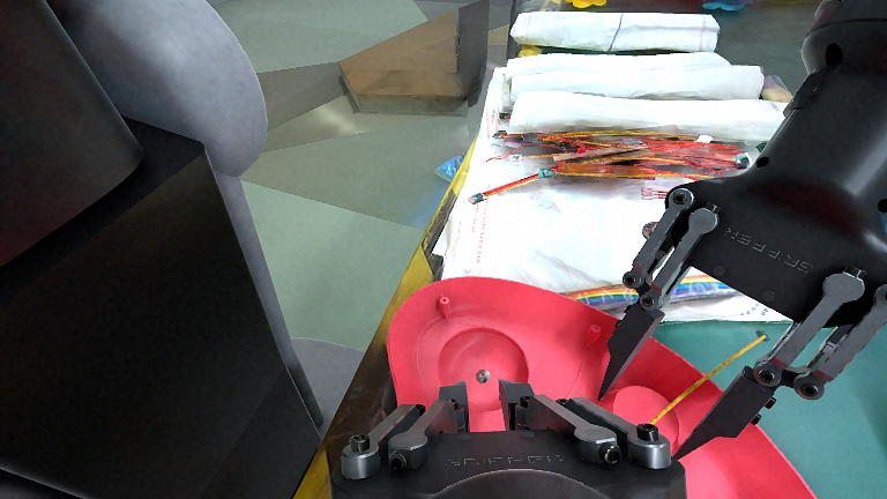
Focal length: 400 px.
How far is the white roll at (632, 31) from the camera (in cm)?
57.3
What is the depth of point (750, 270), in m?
0.173
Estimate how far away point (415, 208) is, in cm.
147.7
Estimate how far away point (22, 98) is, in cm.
14.4
